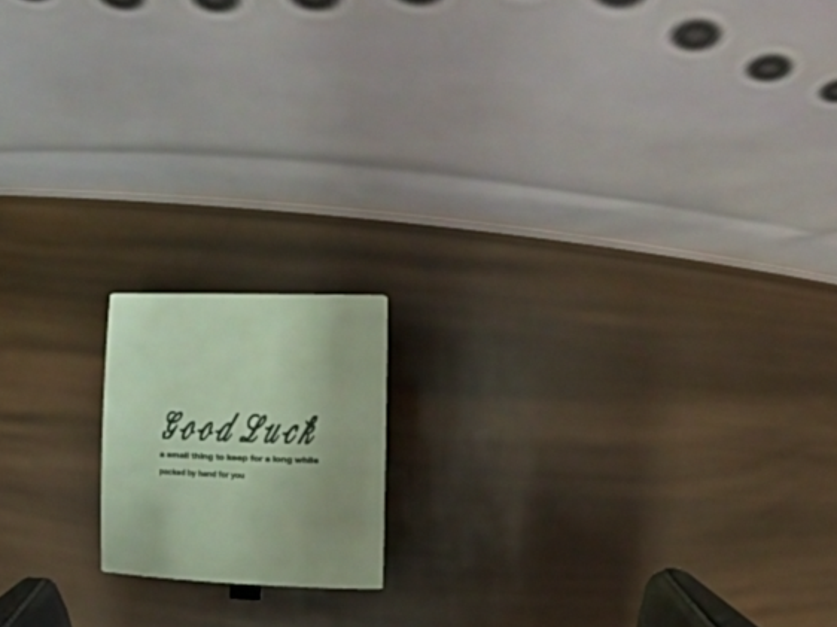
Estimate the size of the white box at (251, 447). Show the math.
Real span ≈ 7.7 cm
Endpoints: (102, 445), (385, 449)
Span in the image = √((385 − 102)² + (449 − 445)²) = 283 px
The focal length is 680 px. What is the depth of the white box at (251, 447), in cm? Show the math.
Depth = focal length × real span / span in the image = 680 × 7.7 / 283 = 18.5 cm
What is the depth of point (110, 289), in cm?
21.7
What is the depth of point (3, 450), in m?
0.210
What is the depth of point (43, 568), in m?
0.204
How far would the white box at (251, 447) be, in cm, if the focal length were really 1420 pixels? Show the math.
Depth = focal length × real span / span in the image = 1420 × 7.7 / 283 = 38.6 cm
